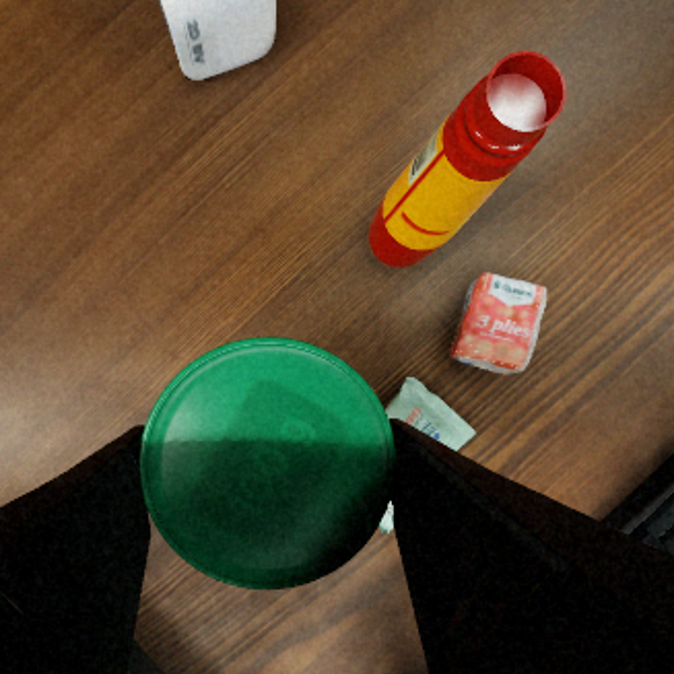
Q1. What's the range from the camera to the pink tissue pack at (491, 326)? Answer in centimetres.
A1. 30.6 cm

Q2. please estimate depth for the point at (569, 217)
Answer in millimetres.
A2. 375 mm

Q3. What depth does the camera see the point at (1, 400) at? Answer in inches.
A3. 8.7 in

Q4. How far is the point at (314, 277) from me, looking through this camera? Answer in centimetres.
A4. 30.9 cm

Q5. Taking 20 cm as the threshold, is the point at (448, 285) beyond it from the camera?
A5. Yes

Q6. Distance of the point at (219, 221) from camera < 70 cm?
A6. Yes

